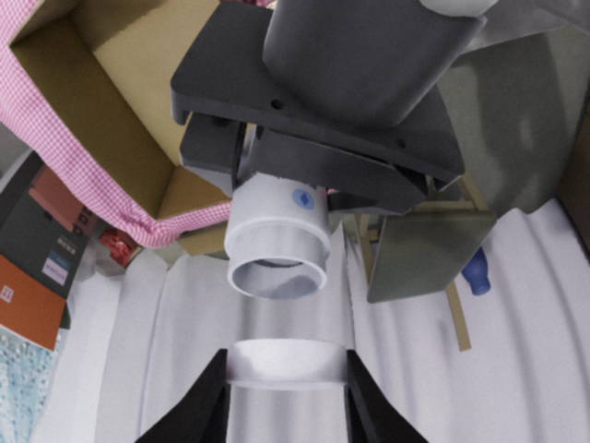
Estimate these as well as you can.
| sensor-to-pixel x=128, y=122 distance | 0.316 meters. |
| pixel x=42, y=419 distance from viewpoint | 0.855 meters. |
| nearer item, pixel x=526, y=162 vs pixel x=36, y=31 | Pixel x=36, y=31. |
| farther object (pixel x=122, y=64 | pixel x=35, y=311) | Pixel x=35, y=311. |
